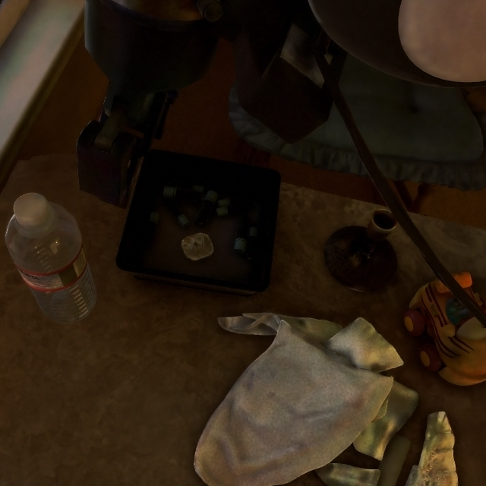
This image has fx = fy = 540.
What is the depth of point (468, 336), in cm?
57.5
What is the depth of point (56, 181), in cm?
69.1
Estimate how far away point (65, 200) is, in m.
0.679
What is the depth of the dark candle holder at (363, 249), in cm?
70.2
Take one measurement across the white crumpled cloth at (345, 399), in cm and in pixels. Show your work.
Real size ~ 21.5 cm
Edges: (224, 399), (418, 399)
Apparent size = 418 - 224 = 194 px
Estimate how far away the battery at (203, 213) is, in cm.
71.1
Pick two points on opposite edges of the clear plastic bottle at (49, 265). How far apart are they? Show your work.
Real size ~ 6.1 cm
Edges: (21, 275), (86, 253)
Apparent size = sqrt((86 - 21)**2 + (275 - 253)**2) = 69 px
